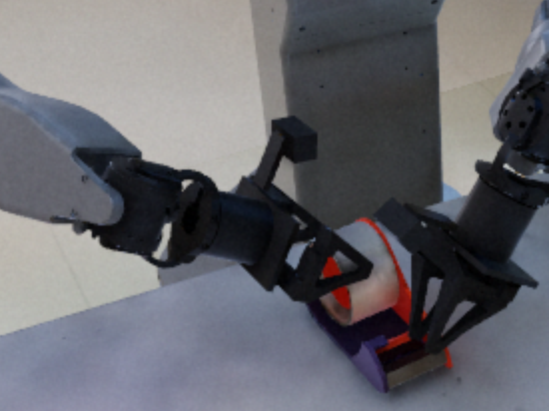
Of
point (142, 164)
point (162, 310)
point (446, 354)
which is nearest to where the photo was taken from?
point (142, 164)

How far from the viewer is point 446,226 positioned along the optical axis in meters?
1.146

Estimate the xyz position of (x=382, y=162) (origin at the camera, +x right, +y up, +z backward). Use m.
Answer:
(0.128, 0.051, -1.672)

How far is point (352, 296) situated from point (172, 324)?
0.626 feet

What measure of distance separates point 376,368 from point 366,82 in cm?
48.1

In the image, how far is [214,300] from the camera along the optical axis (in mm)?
1366

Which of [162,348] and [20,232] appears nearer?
[162,348]

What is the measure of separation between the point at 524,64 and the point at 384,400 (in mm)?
319

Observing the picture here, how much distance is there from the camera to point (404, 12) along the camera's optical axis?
5.047ft

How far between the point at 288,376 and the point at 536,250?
0.960ft

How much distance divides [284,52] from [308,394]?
1.520 ft

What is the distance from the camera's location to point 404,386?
4.060ft

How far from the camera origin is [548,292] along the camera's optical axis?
1324mm

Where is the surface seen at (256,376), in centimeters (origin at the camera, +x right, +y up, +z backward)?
(-1.6, -15.4, -126.9)

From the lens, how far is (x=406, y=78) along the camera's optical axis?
1617mm

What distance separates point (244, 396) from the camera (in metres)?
1.249

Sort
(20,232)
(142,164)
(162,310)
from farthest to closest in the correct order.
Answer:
1. (20,232)
2. (162,310)
3. (142,164)

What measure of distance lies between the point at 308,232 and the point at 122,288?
138.4cm

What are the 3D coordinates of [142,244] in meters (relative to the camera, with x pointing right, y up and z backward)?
(-0.106, -0.031, -1.141)

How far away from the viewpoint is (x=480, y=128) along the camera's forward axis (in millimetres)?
2988

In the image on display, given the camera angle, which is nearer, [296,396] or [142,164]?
[142,164]

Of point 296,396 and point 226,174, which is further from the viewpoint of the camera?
point 226,174

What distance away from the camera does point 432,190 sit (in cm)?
171.3
